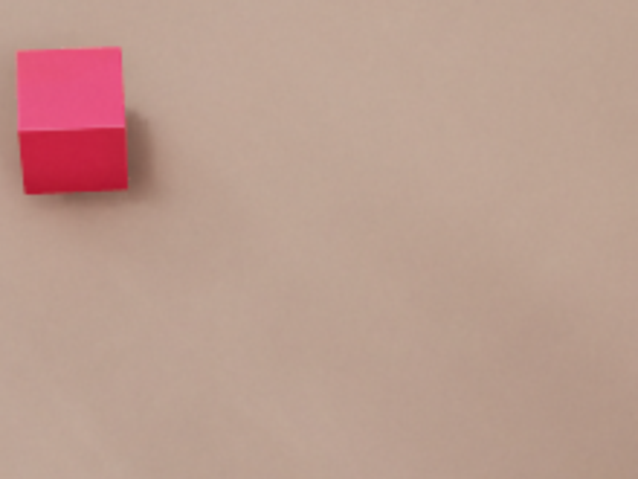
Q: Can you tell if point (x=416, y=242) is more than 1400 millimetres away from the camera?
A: nope
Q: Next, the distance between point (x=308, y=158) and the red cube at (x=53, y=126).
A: The red cube at (x=53, y=126) lies at a distance from point (x=308, y=158) of about 94 millimetres.
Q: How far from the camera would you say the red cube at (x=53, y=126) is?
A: Looking through the camera, the red cube at (x=53, y=126) is about 745 millimetres away.
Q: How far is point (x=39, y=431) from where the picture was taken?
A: The camera is separated from point (x=39, y=431) by 718 millimetres.
